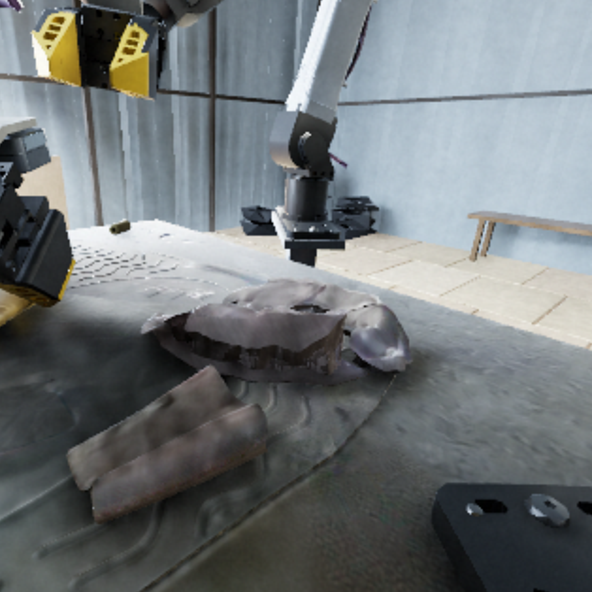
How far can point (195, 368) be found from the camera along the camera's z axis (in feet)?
0.737

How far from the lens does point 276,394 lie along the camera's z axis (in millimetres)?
215

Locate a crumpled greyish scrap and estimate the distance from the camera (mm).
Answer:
(242, 330), 223 mm

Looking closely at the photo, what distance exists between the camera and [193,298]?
32.8cm

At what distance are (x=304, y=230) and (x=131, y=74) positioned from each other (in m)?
0.283

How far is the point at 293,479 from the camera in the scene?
162 millimetres

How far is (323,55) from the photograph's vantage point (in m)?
0.543

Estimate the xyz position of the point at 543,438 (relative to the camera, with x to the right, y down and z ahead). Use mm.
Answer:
(109, 68, 215)

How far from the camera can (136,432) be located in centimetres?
15.8

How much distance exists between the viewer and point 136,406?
190 mm

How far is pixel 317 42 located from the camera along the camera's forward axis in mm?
546

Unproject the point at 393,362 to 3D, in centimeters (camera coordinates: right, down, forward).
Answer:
(4.7, 3.9, 24.5)
